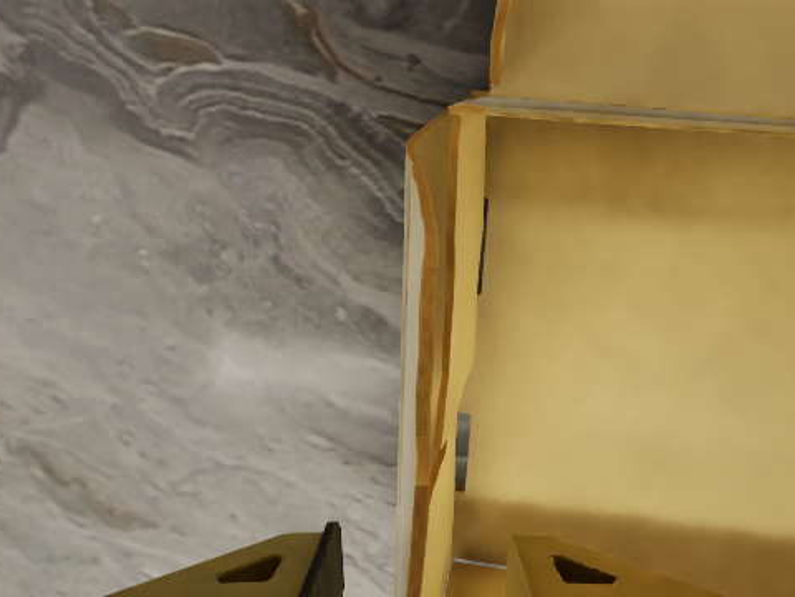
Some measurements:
Along the gripper's pointing direction, the spot at (661, 380) lies ahead of the fingertips by 5 cm.
The gripper-frame move from the fingertips to the spot at (751, 17) is 4 cm to the right, 6 cm up and 2 cm forward.
To line up with the spot at (491, 372), the gripper must shift right.
The TCP must translate sideways to align with the spot at (661, 380), by 4 cm to the right.
